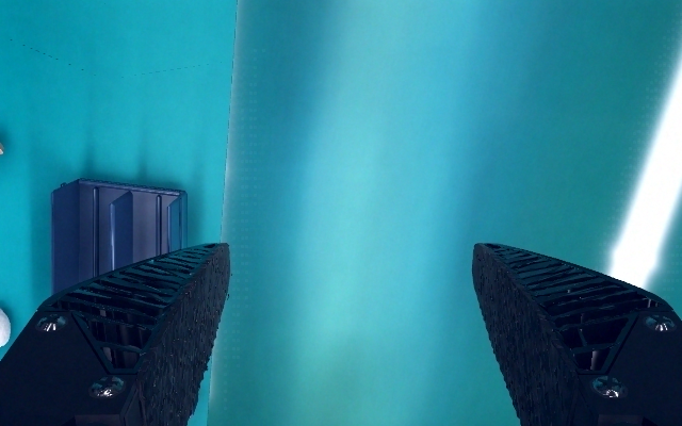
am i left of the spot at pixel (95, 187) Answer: No
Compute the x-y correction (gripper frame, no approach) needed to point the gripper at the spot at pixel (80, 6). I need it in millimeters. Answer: It's 88 mm to the left and 55 mm up.
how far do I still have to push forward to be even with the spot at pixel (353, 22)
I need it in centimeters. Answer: Roughly 6.8 cm ahead of the tips.
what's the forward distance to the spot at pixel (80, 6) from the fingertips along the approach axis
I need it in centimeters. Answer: About 6.9 cm, forward only.
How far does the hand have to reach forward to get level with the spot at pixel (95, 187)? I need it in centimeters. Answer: I'd say 6.5 cm.
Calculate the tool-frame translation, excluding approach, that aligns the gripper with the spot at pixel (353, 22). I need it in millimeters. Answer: The alignment correction needed for the spot at pixel (353, 22) in the gripper frame is 1 mm to the right and 50 mm up.
